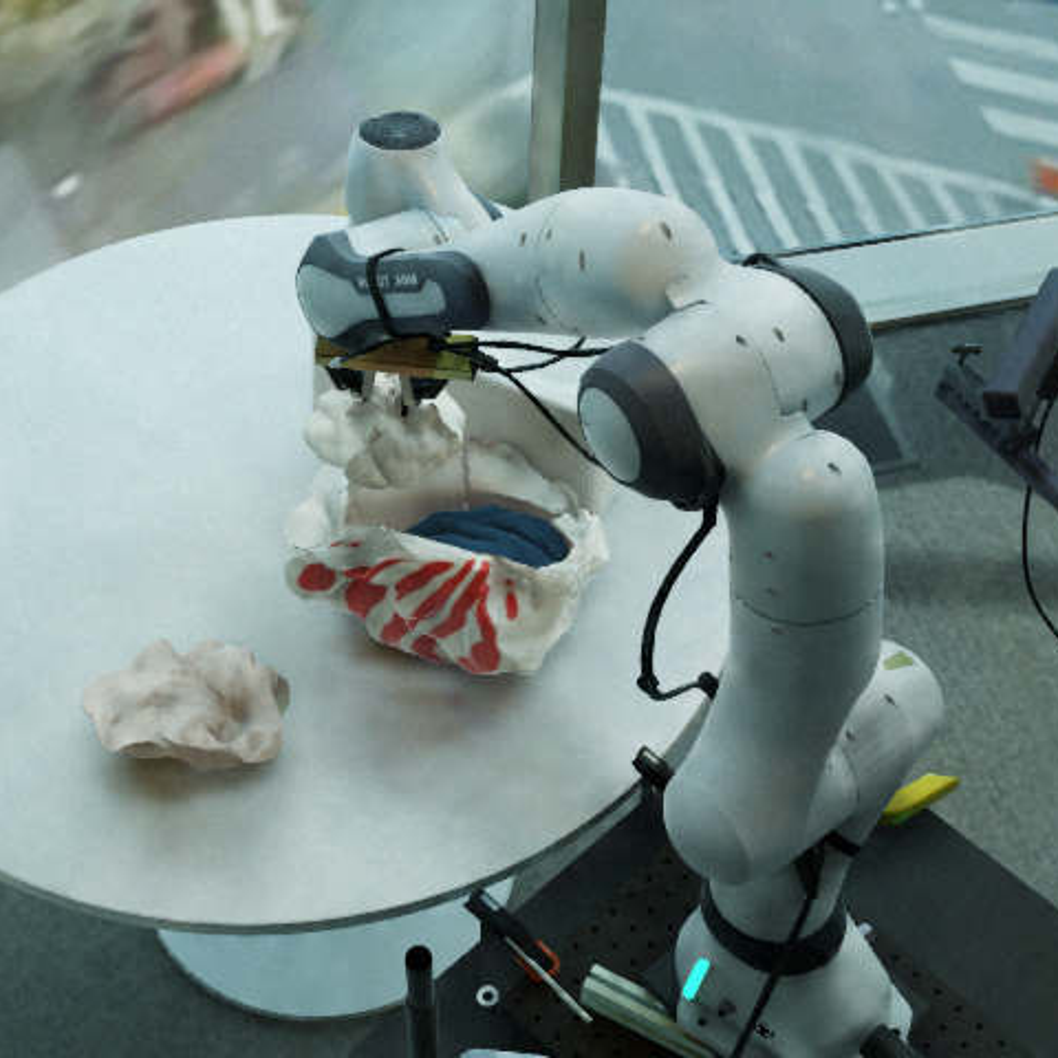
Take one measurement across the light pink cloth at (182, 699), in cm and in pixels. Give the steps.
Actual size ≈ 18.8 cm
Opposite edges: (92, 681), (281, 719)
Size in the image = √((281 − 92)² + (719 − 681)²) = 193 px
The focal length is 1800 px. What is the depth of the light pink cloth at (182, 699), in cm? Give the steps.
Distance = focal length × actual size / size in the image = 1800 × 18.8 / 193 = 175.3 cm
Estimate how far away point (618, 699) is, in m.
1.879
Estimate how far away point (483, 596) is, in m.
1.796
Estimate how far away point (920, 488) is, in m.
3.129
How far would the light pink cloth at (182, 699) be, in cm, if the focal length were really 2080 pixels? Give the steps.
Distance = focal length × actual size / size in the image = 2080 × 18.8 / 193 = 202.6 cm
